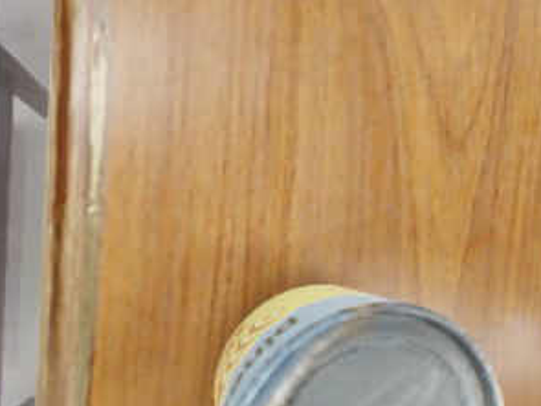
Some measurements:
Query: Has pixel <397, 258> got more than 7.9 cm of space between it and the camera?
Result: yes
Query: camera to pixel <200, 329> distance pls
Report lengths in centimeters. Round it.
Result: About 13 cm from the camera.
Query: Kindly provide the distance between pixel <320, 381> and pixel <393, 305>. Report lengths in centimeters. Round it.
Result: That's roughly 2 cm.
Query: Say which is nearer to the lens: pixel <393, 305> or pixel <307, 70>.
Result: Pixel <393, 305> sits closer.
